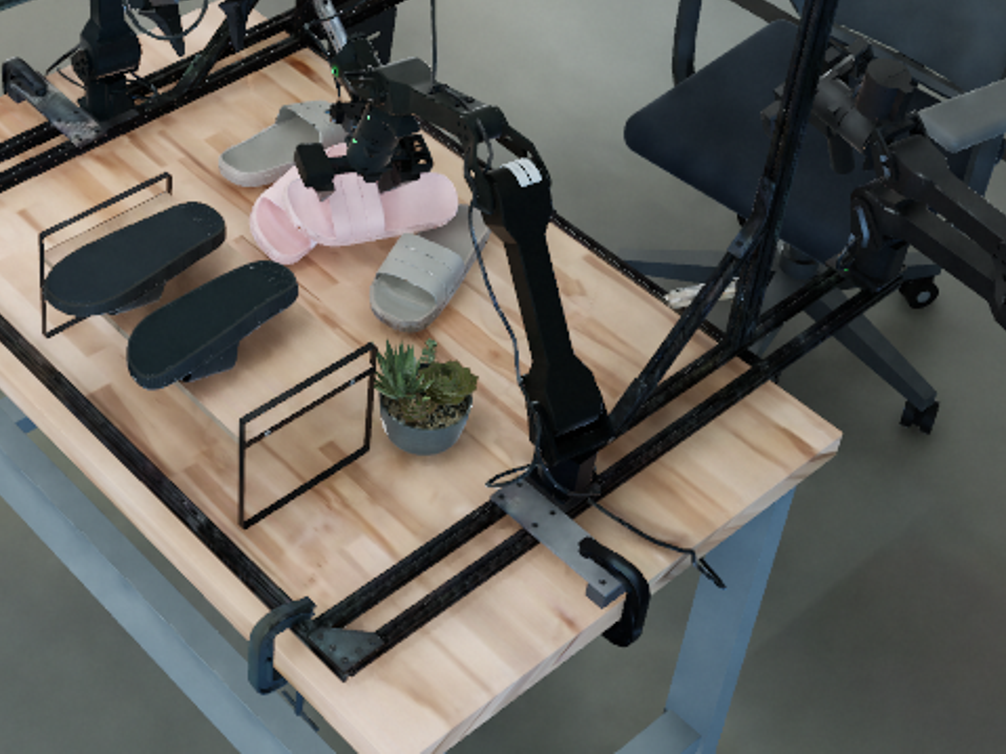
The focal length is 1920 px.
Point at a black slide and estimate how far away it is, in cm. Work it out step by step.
Pixel: (179, 236)
Endpoints: (50, 304), (226, 225)
Size in pixels = sqrt((226 - 50)^2 + (304 - 225)^2) = 193 px
Physical size ≈ 23.7 cm
Depth = focal length * physical size / size in pixels = 1920 * 23.7 / 193 = 235.8 cm
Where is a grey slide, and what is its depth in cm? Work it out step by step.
Pixel: (431, 255)
Endpoints: (395, 243), (459, 286)
Size in pixels = sqrt((459 - 395)^2 + (286 - 243)^2) = 77 px
Physical size ≈ 10.3 cm
Depth = focal length * physical size / size in pixels = 1920 * 10.3 / 77 = 256.8 cm
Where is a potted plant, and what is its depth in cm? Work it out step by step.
Pixel: (421, 398)
Endpoints: (401, 449), (430, 361)
Size in pixels = sqrt((430 - 401)^2 + (449 - 361)^2) = 93 px
Physical size ≈ 11.5 cm
Depth = focal length * physical size / size in pixels = 1920 * 11.5 / 93 = 237.4 cm
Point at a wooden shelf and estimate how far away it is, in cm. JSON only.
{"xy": [286, 385], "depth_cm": 223.3}
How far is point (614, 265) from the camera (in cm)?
263.6
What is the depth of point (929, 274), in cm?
377.3
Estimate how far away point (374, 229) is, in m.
2.570
